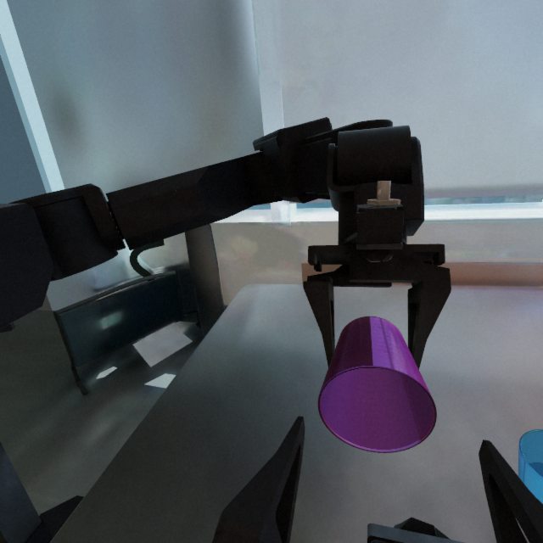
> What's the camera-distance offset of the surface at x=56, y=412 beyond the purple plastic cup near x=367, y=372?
The depth of the surface at x=56, y=412 minus the depth of the purple plastic cup near x=367, y=372 comes out to 1.296m.
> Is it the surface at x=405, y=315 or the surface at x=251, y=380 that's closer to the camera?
Of the surface at x=251, y=380 and the surface at x=405, y=315, the one nearer the lens is the surface at x=251, y=380.
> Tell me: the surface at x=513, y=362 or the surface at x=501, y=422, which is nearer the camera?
In the depth comparison of the surface at x=513, y=362 and the surface at x=501, y=422, the closer one is the surface at x=501, y=422.
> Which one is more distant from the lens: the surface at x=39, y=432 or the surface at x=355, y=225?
Of the surface at x=39, y=432 and the surface at x=355, y=225, the one with the larger depth is the surface at x=39, y=432.
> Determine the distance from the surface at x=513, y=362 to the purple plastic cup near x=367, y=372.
From the surface at x=513, y=362 to the purple plastic cup near x=367, y=372 it is 0.435m.
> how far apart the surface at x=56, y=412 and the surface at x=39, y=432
The distance of the surface at x=56, y=412 from the surface at x=39, y=432 is about 0.115m.
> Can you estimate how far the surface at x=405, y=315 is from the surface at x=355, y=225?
As the crow flies, the surface at x=355, y=225 to the surface at x=405, y=315 is 0.548m.
